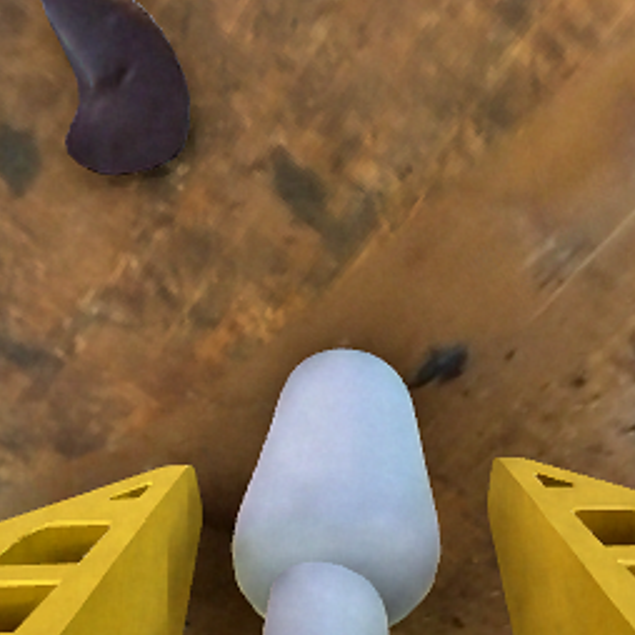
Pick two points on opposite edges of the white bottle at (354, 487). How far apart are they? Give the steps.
Real size ≈ 2.8 cm
Opposite edges: (252, 479), (432, 493)
Size in pixels = √((432 − 252)² + (493 − 479)²) = 181 px
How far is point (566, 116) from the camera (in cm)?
8.8
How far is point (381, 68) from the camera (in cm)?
8.5
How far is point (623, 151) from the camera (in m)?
0.090
